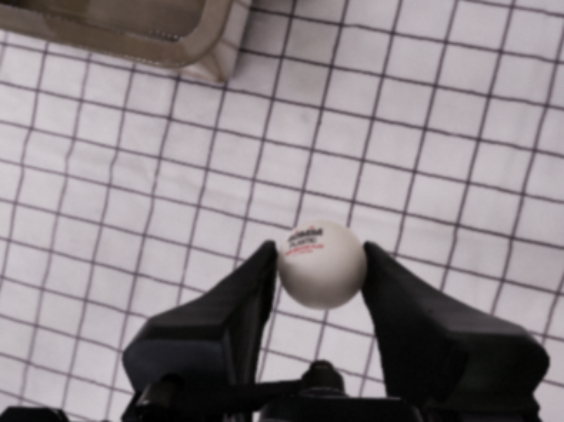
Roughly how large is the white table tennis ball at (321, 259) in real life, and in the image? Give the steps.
True span ≈ 3.7 cm
Opposite edges: (321, 219), (321, 310)
Apparent span = 310 - 219 = 91 px
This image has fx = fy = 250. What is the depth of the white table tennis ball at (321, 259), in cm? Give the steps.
Depth = focal length * true span / apparent span = 250 * 3.7 / 91 = 10.2 cm
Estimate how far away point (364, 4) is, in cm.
22.7
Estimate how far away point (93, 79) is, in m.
0.249
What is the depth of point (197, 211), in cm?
24.0
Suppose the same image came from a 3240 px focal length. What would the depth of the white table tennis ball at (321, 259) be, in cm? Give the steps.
Depth = focal length * true span / apparent span = 3240 * 3.7 / 91 = 131.7 cm
